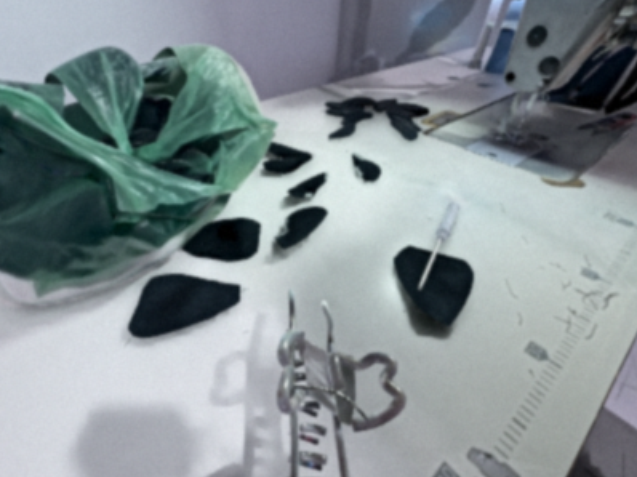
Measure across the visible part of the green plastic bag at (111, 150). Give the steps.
Physical span ≈ 18.0 cm
Edges: (91, 49), (137, 275)
Apparent span = √((137 - 91)² + (275 - 49)²) = 231 px
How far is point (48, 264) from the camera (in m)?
0.20
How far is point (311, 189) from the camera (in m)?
0.31
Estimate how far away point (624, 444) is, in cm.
57.9
